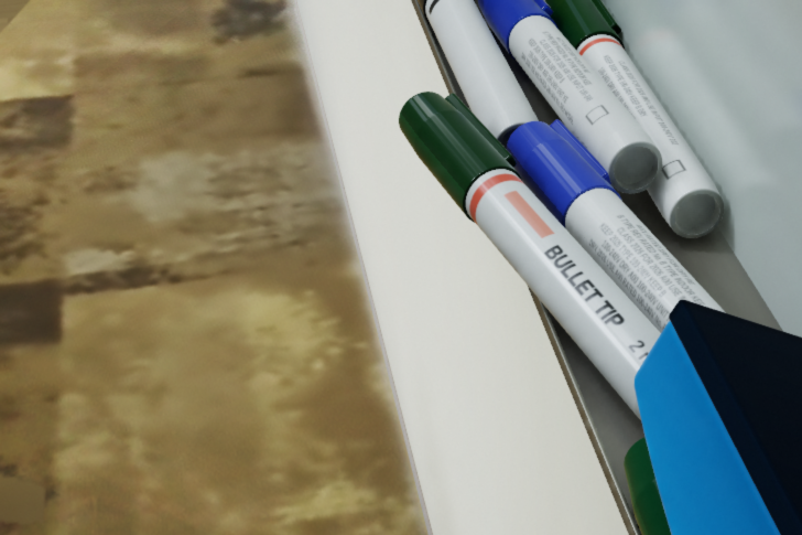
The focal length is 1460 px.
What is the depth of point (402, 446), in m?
1.559
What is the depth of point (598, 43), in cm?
45.3
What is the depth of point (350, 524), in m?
1.463
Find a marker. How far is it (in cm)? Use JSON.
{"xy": [603, 335], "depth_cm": 33.2}
